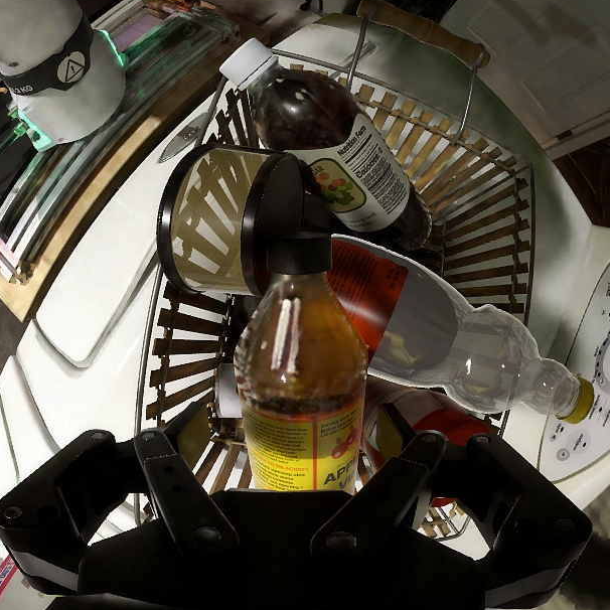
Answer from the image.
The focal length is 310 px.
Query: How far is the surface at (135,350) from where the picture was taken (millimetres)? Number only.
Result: 237
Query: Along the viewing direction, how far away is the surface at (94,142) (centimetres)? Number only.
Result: 31.2
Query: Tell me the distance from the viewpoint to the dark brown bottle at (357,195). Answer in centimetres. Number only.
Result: 18.7
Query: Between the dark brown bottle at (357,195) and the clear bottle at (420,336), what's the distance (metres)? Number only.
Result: 0.094
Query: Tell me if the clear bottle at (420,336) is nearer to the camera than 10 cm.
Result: Nope
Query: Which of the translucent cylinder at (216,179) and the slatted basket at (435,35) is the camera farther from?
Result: slatted basket
